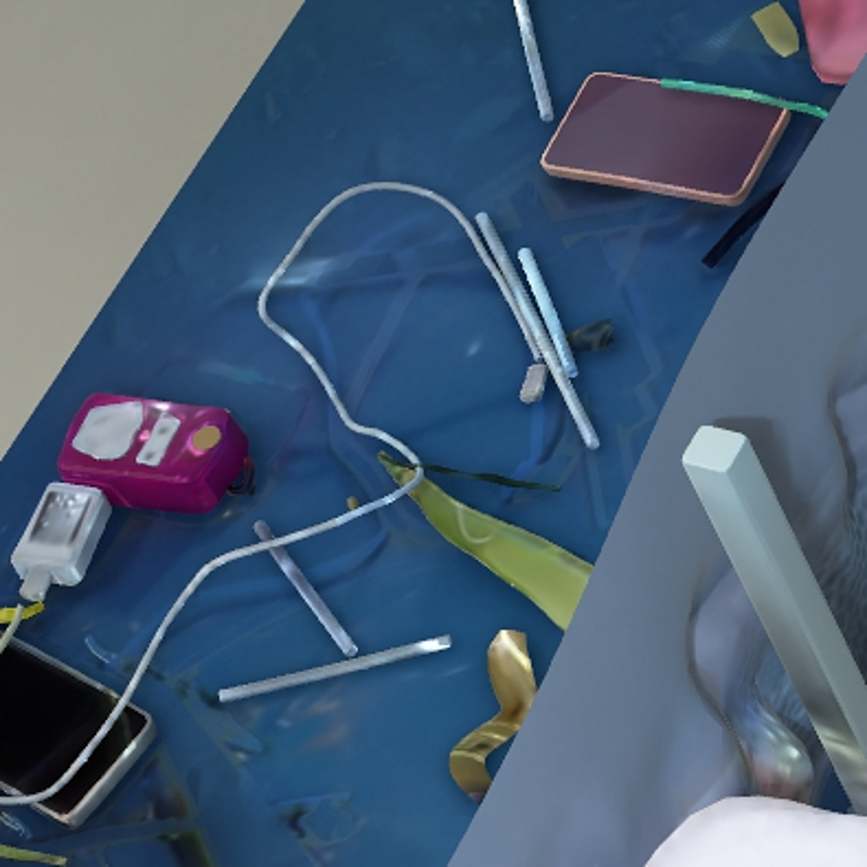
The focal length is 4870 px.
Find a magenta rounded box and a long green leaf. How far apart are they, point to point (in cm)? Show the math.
Magenta rounded box: at (163, 477), depth ≈ 273.2 cm
Long green leaf: at (527, 571), depth ≈ 260.7 cm
Difference across the image ≈ 20.2 cm
Depth difference = 273.2 - 260.7 = 12.5 cm
Straight-line distance = √(difference across the image² + depth difference²) = √(20.2² + 12.5²) = 23.8 cm
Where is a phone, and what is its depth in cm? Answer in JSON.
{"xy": [725, 163], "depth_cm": 274.0}
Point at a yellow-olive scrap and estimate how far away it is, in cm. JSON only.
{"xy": [769, 16], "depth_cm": 280.8}
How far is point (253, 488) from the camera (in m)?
2.744
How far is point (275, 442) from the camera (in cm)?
275.8
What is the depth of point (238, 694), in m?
2.651
